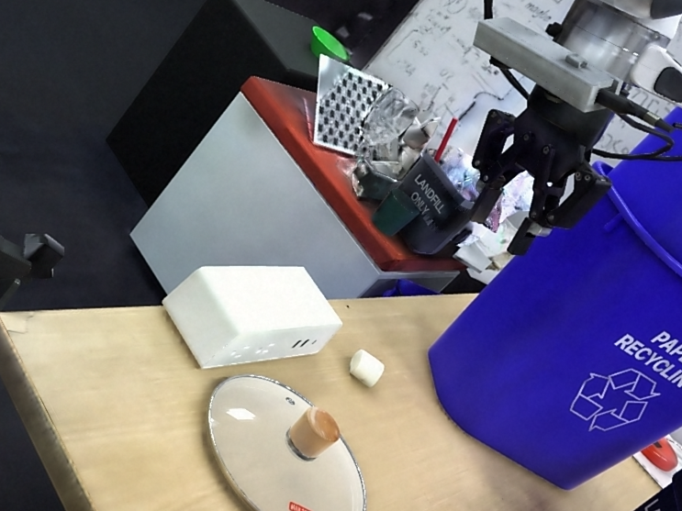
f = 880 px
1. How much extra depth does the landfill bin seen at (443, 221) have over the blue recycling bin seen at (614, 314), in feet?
2.9 ft
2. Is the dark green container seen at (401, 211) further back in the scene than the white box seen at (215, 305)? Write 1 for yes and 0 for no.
1
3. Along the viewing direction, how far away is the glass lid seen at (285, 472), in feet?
2.3 ft
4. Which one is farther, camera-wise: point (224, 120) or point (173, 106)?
point (173, 106)
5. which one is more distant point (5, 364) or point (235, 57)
point (235, 57)
